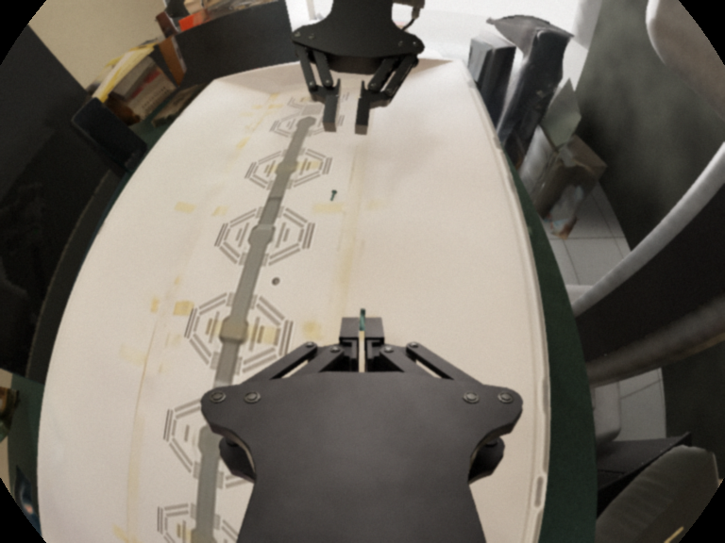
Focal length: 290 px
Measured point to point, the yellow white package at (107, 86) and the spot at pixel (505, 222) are 725 mm apart.
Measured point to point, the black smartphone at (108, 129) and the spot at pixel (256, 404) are 541 mm apart.
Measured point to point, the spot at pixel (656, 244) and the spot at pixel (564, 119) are 1090 mm apart.
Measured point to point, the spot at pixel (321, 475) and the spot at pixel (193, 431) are 171 mm apart.
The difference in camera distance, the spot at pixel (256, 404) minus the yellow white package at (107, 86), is -262 mm.
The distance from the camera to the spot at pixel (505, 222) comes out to 178 mm.
